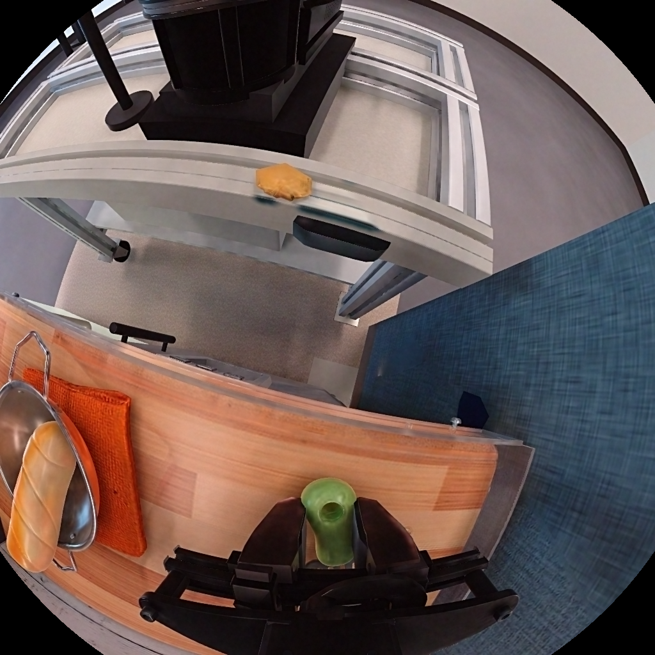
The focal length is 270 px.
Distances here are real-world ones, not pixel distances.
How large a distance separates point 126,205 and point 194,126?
1.108 ft

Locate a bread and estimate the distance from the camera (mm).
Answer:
(54, 471), 71 mm

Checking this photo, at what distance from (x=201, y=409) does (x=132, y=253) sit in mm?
723

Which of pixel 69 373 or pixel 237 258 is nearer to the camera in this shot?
pixel 69 373

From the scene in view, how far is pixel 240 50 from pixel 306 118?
0.07 metres

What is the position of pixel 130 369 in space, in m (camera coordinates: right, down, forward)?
(-0.100, 0.021, 0.113)

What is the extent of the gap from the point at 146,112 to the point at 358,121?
0.19 meters

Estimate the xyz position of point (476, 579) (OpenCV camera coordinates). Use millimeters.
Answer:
(43, 73, 46)

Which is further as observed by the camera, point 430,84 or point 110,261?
point 110,261

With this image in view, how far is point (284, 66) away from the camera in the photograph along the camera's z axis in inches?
4.62

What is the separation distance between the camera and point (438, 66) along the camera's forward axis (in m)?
0.24

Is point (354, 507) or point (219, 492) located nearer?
point (354, 507)

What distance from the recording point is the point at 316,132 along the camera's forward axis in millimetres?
188

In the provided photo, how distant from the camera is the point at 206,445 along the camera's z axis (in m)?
0.12

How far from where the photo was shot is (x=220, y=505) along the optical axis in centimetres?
11.2

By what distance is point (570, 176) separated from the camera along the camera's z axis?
0.95 metres

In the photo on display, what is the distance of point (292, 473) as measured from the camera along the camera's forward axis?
0.391ft

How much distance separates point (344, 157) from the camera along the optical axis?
201 mm
